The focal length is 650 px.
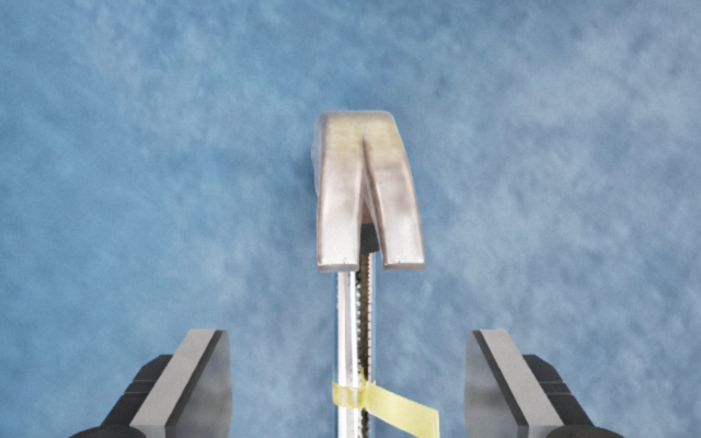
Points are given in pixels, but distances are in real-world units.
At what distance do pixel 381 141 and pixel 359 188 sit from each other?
17mm

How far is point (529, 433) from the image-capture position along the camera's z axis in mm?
92

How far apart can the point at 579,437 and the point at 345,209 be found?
71mm

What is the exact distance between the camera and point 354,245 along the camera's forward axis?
13.7 centimetres

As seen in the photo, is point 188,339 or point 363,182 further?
point 363,182

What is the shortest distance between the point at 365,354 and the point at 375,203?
6.1 cm

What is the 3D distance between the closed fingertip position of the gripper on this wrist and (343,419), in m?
0.068

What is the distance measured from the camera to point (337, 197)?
14.2 cm

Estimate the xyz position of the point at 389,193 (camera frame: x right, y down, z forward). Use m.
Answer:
(0.009, -0.006, 0.143)

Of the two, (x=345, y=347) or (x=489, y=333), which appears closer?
(x=489, y=333)

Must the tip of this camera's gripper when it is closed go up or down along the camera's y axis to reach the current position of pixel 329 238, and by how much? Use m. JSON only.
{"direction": "up", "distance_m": 0.028}

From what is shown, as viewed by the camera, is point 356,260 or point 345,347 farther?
point 345,347

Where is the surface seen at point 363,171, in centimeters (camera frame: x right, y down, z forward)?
(0.3, -1.1, 14.7)

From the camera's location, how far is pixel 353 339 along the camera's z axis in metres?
0.185

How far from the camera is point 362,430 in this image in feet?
0.620

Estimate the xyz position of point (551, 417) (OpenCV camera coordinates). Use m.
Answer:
(0.029, 0.029, 0.093)

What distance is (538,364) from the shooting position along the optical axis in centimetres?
11.9

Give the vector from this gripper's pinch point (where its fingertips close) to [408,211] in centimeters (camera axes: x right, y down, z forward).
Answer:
(1.3, -3.4, 1.5)

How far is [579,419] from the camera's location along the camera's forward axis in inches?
3.95

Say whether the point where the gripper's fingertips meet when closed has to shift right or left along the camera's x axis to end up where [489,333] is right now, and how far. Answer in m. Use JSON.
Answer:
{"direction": "right", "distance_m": 0.027}

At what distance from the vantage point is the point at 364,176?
14.7cm

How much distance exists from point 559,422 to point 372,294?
97 mm

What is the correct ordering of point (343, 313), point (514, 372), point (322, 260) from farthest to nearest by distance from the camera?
point (343, 313), point (322, 260), point (514, 372)

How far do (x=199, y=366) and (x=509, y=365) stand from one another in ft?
0.172

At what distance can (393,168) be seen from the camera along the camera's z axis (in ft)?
0.484

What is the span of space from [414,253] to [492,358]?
32mm

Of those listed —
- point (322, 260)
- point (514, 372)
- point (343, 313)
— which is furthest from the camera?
point (343, 313)
